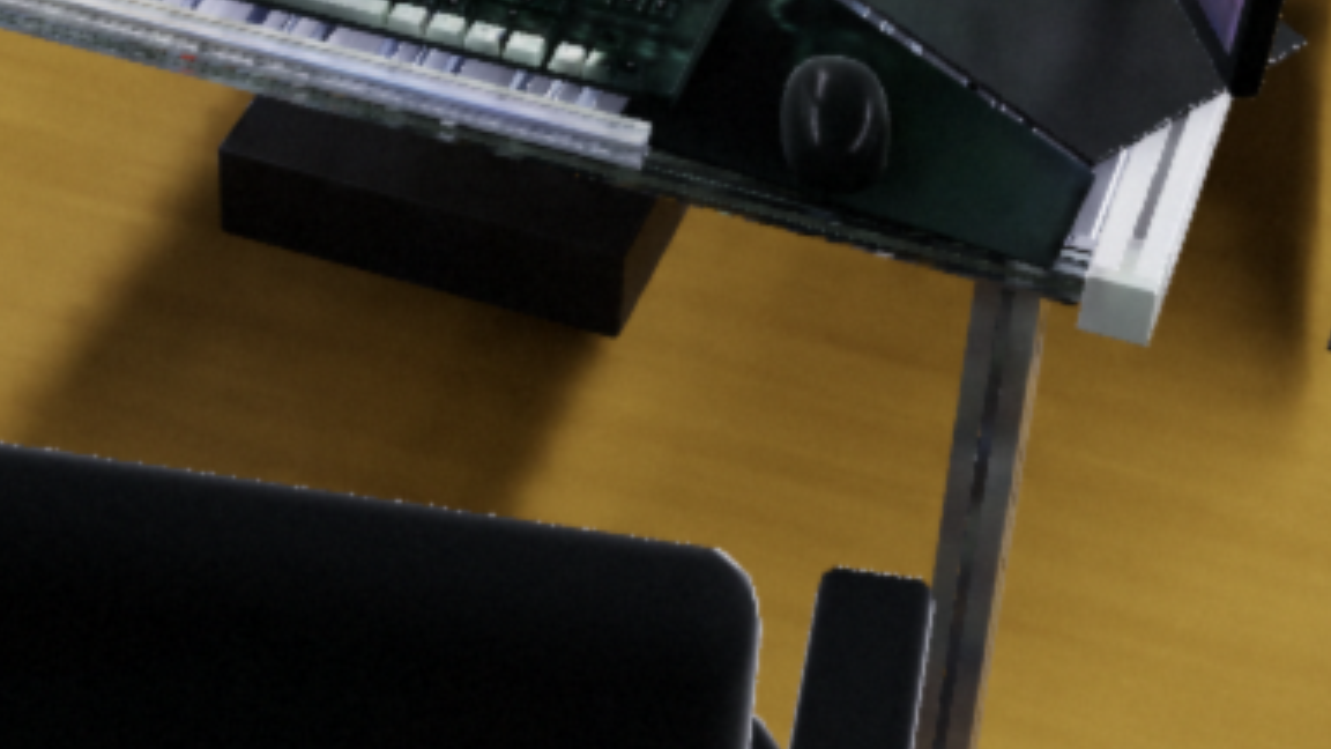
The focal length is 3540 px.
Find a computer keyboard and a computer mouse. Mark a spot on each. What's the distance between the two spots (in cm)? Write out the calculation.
Computer keyboard: pixel (486, 15), depth: about 201.8 cm
Computer mouse: pixel (850, 126), depth: about 194.6 cm
Difference in the image plane: about 21.7 cm
Depth difference = 201.8 - 194.6 = 7.2 cm
Total distance = sqrt(difference in the image plane^2 + depth difference^2) = sqrt(21.7^2 + 7.2^2) = 22.9 cm
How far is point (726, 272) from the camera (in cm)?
302.4
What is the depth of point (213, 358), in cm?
288.9
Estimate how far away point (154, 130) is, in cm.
310.4
